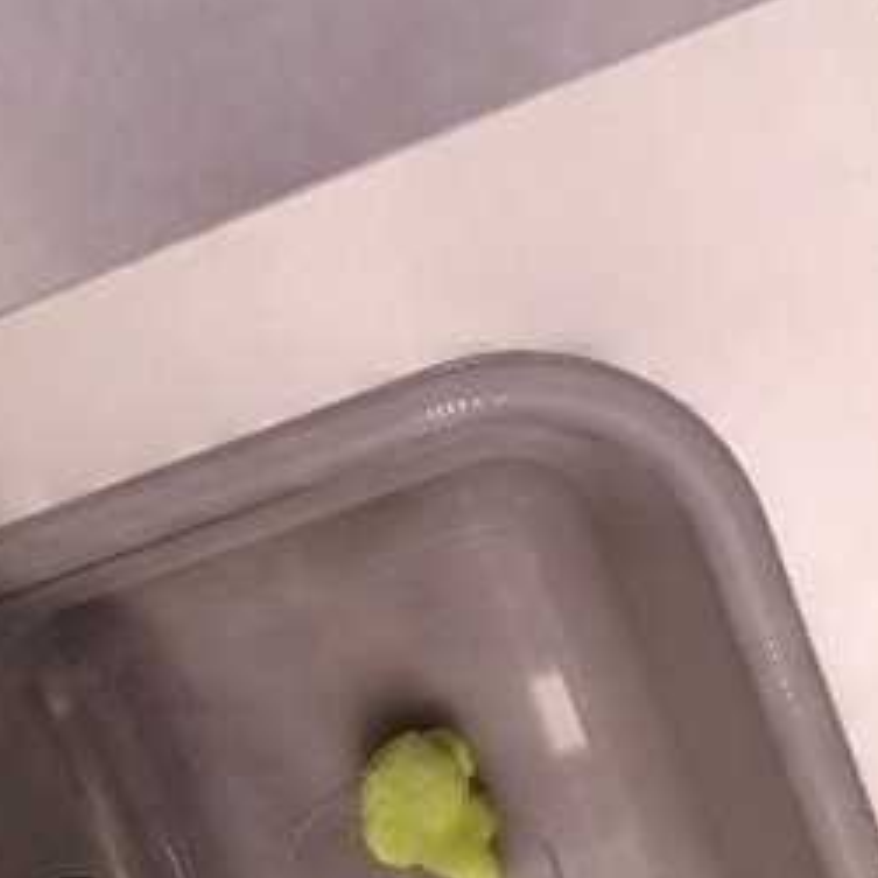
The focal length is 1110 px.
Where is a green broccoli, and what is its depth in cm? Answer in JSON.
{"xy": [397, 813], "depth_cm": 23.3}
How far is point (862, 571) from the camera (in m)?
0.186
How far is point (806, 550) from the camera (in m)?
0.186
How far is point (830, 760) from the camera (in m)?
0.182
